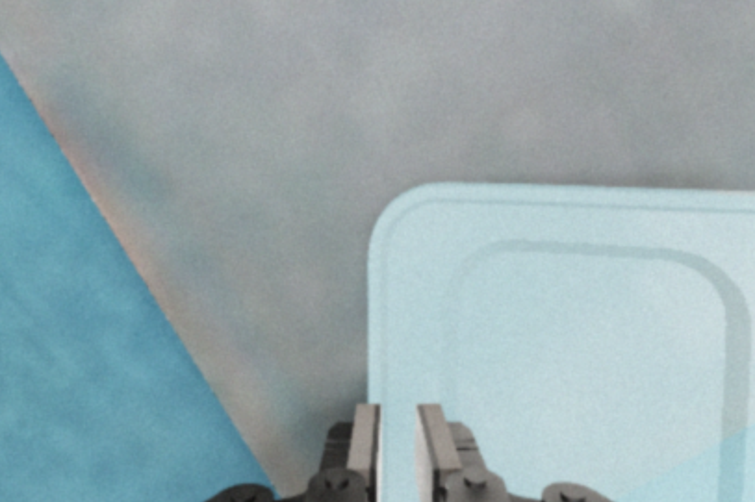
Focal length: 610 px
Along the approach axis, how far is the point at x=637, y=89 ahead of the jaws?
14 mm

Which direction, left or right, aligns the end effector with the point at x=637, y=89?
Right

Relative to the claw's center line in the wrist camera, how far up or down is the point at x=637, y=89?
96 mm up

